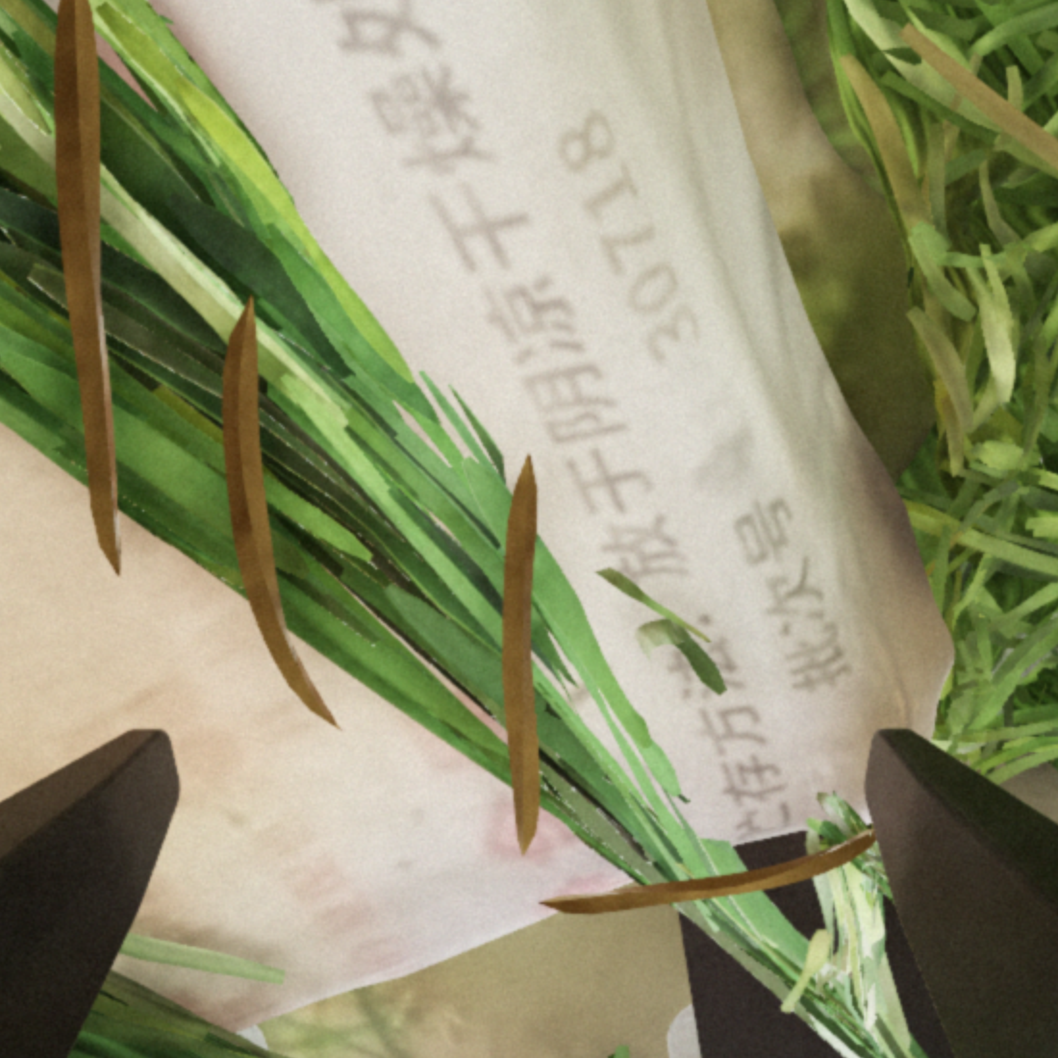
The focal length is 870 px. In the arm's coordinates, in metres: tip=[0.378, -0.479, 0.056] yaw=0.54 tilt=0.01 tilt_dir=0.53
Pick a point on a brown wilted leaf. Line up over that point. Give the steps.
Brown wilted leaf: at (245, 408)
Going straight down, the gripper lands at: (529, 653)
Gap right in the image ≈ -0.039 m
Gap up in the image ≈ 0.038 m
Image right, in the arm's axes = (cos(yaw), sin(yaw)) = (cos(0.54), sin(0.54)) = (0.858, 0.514)
Image up, in the arm's axes = (-sin(yaw), cos(yaw)) = (-0.514, 0.858)
Move = gap right * image right + gap up * image up = -0.039 * (0.858, 0.514) + 0.038 * (-0.514, 0.858) = (-0.053, 0.013) m
Target = tip + move = (0.378, -0.479) + (-0.053, 0.013) = (0.325, -0.466) m
Length of the move = sqrt((-0.053)^2 + 0.013^2) = 0.055 m
Already lined up (within 0.02 m)? 0.055 >= 0.02, so no
